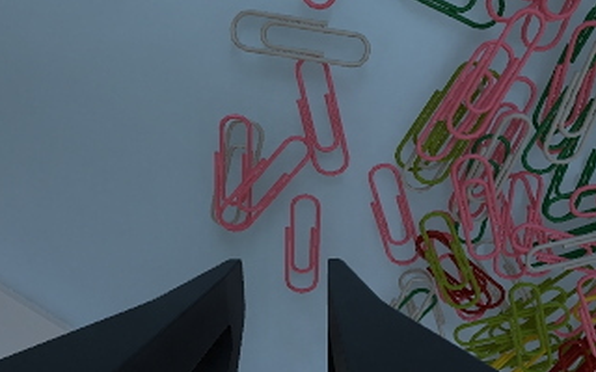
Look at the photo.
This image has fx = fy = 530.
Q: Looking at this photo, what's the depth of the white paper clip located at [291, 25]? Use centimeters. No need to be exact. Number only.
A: 10
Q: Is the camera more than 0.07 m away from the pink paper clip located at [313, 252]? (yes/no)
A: yes
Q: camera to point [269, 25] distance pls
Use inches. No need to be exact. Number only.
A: 4
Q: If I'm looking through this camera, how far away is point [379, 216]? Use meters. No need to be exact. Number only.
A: 0.12
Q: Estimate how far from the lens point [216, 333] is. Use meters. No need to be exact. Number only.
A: 0.09
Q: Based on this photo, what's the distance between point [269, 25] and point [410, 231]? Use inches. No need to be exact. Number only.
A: 2
